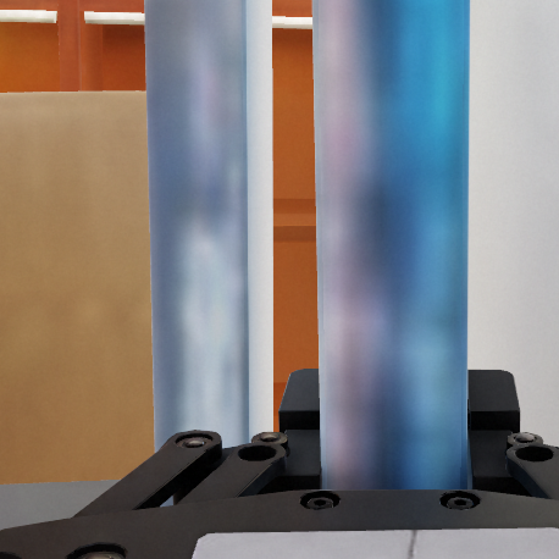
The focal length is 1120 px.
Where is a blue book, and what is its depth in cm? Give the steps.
Pixel: (385, 238)
Edge pixels: (315, 172), (469, 172)
Span in the image = 469 − 315 = 154 px
Physical span ≈ 2.0 cm
Depth = focal length × physical span / span in the image = 1120 × 2.0 / 154 = 14.5 cm
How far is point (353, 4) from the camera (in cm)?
14.0
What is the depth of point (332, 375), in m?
0.150
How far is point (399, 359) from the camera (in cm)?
14.9
